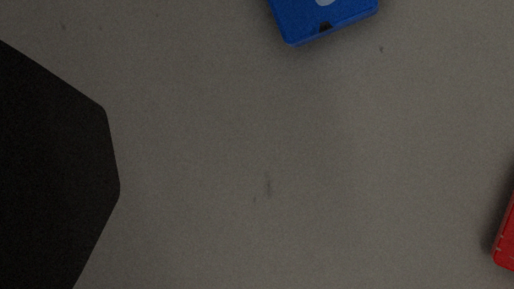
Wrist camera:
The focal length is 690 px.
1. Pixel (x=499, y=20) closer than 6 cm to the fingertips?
nope
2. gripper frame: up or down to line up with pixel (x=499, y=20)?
down
